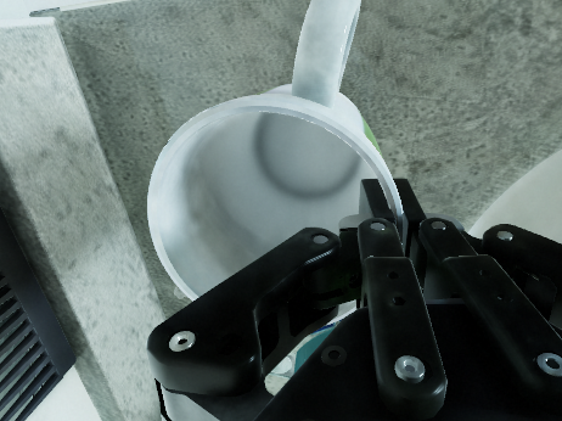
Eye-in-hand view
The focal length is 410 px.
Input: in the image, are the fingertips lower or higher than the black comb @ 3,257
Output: higher
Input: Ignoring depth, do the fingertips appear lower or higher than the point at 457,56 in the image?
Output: lower
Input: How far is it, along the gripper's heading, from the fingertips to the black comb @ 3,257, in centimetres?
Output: 4.1 centimetres
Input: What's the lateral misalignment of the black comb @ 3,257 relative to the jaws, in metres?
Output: 0.195 metres left
